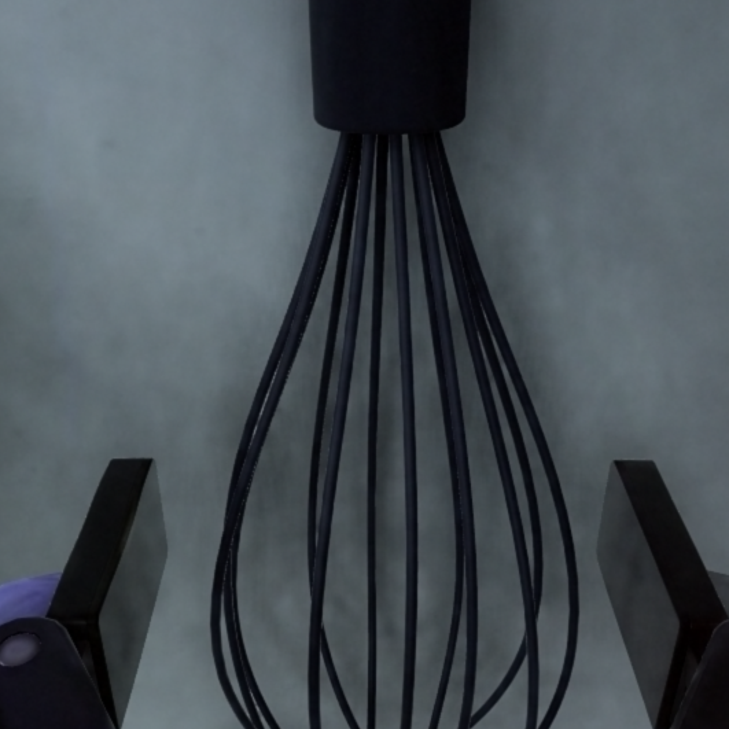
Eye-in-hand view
- What's the distance to the point at column 148, row 50 from the camera position?
- 0.141 m
- What's the distance to the point at column 488, row 235 from the camera position?
- 0.151 m
- What's the distance to the point at column 625, row 371 from the camera position?
- 0.161 m
- What's the distance to the point at column 183, row 481 from the camera position?
- 0.181 m
- What's the distance to the point at column 83, row 100 from the camera position?
- 0.146 m
- What's the distance to the point at column 295, row 661 from the camera position?
- 0.203 m
